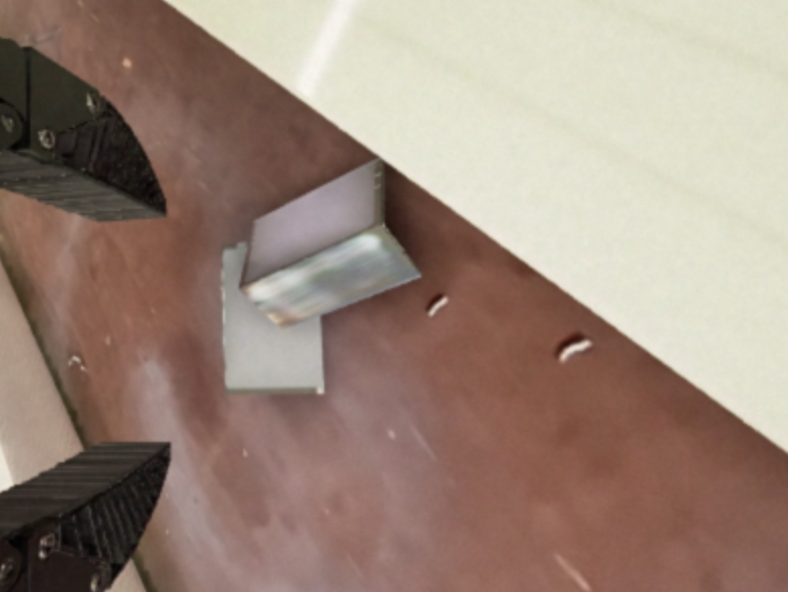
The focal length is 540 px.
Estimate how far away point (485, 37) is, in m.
0.124
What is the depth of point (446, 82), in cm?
13.0
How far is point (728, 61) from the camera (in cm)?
9.5
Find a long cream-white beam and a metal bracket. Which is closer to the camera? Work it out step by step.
Long cream-white beam: pixel (596, 92), depth ≈ 10.9 cm
Metal bracket: pixel (329, 268), depth ≈ 17.5 cm
Depths: 10.9 < 17.5
Closer: long cream-white beam
